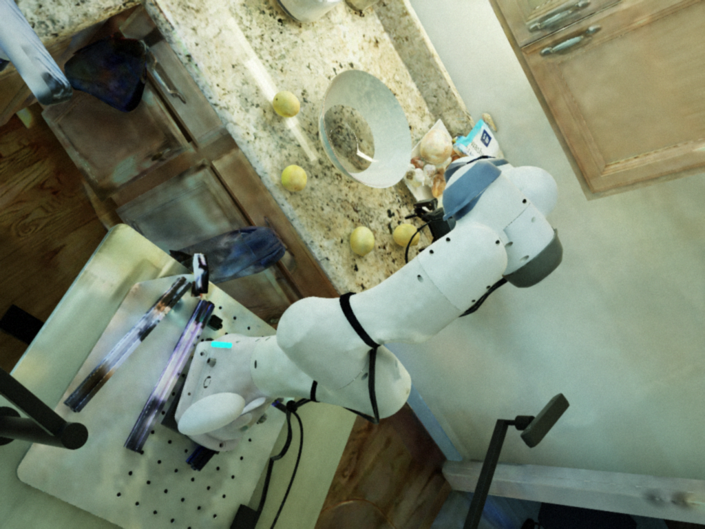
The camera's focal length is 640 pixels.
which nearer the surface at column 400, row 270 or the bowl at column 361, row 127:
the surface at column 400, row 270
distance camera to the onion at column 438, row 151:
1.73 m
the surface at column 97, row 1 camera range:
1.24 m
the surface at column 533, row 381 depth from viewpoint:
2.37 m
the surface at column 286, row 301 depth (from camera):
1.74 m
